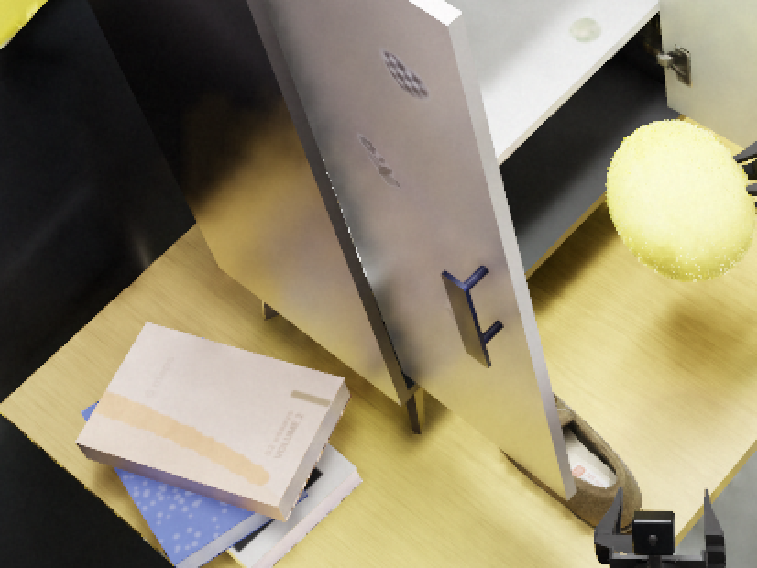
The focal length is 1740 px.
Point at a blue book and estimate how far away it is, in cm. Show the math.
Pixel: (206, 535)
Edges: (172, 560), (193, 493)
Size in the image = √((193 - 172)² + (560 - 493)²) = 70 px
True size ≈ 8.2 cm
Depth = focal length × true size / size in the image = 1740 × 8.2 / 70 = 203.8 cm
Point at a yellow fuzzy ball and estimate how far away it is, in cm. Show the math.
Pixel: (697, 215)
Edges: (631, 133), (729, 269)
Size in the image = √((729 - 631)² + (269 - 133)²) = 168 px
True size ≈ 18.1 cm
Depth = focal length × true size / size in the image = 1740 × 18.1 / 168 = 187.5 cm
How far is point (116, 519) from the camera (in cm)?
259.2
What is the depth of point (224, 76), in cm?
161.4
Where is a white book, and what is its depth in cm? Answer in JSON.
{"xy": [323, 477], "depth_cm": 205.6}
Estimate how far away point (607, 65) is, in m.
2.25
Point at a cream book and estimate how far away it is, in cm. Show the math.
Pixel: (204, 400)
Edges: (109, 384), (322, 452)
Size in the image = √((322 - 109)² + (452 - 384)²) = 224 px
True size ≈ 27.4 cm
Depth = focal length × true size / size in the image = 1740 × 27.4 / 224 = 212.8 cm
